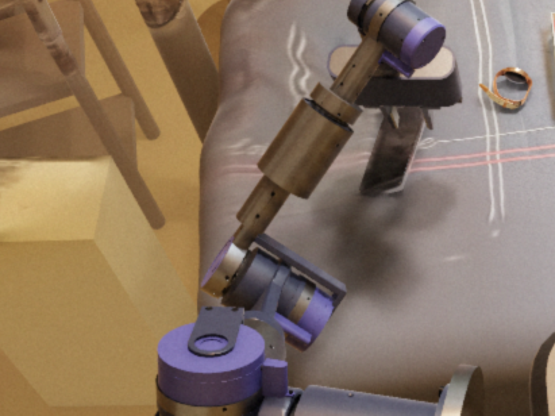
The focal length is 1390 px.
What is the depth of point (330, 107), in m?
1.560
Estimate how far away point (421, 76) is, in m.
1.702
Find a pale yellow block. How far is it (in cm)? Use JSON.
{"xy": [74, 226], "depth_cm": 213.5}
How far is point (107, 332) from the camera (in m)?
2.374
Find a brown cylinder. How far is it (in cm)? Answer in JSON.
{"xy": [182, 38], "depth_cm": 231.1}
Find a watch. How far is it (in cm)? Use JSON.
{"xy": [519, 77], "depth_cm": 201.1}
